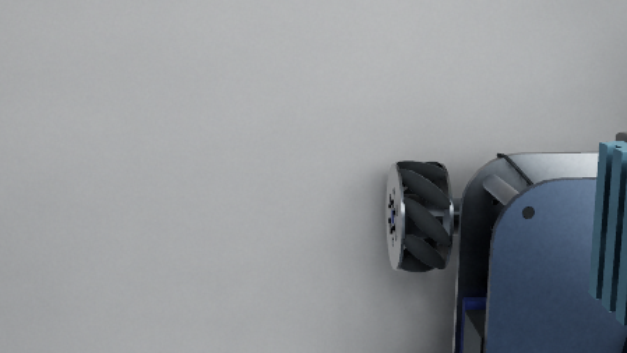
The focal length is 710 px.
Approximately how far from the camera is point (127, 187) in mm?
969

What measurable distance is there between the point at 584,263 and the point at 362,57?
387 millimetres

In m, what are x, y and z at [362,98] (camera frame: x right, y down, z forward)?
(0.065, -0.104, 0.954)

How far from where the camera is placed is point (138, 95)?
94.2cm

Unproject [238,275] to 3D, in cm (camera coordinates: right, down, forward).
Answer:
(-10.7, 14.1, 100.3)

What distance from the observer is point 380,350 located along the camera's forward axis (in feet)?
3.40

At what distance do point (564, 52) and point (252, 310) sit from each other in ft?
1.81

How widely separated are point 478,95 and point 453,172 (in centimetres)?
10.8

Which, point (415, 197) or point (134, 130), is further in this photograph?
point (134, 130)

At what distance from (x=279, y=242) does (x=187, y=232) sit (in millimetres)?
130

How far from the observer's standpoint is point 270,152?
0.97 metres

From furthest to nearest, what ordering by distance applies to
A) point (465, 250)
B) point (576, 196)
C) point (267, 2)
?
point (267, 2) → point (465, 250) → point (576, 196)

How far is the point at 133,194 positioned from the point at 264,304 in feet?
0.80

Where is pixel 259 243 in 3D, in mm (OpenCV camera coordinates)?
(-77, 94, 994)

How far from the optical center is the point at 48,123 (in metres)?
0.95

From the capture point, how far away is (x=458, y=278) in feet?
2.86

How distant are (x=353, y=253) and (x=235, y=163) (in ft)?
0.69

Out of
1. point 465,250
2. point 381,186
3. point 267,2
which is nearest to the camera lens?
point 465,250

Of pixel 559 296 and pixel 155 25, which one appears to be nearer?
pixel 559 296

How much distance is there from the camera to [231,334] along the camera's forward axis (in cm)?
102.3

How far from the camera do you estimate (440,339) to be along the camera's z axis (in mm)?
1036

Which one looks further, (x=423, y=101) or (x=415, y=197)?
(x=423, y=101)

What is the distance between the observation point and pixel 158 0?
3.009 feet
